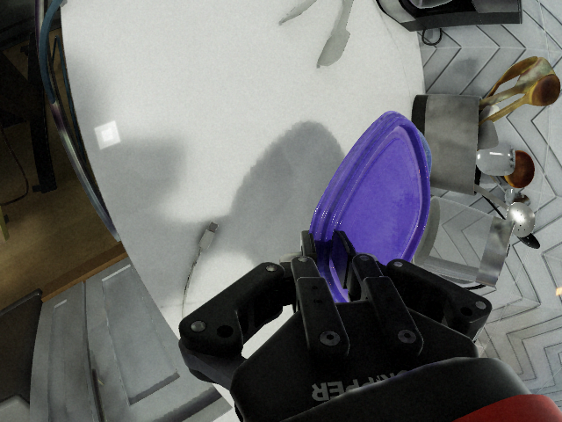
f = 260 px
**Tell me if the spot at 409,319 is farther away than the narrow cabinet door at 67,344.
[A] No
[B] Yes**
A

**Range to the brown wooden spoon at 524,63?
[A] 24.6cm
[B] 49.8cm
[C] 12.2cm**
A

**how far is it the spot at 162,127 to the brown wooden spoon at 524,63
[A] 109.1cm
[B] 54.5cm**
B

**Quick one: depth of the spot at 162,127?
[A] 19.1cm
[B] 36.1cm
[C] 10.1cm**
A

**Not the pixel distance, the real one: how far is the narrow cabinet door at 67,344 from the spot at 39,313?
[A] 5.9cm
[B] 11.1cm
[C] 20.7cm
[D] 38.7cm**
D

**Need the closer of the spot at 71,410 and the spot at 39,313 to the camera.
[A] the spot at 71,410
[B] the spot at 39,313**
A

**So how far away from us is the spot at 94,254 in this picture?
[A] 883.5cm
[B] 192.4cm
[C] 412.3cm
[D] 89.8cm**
D

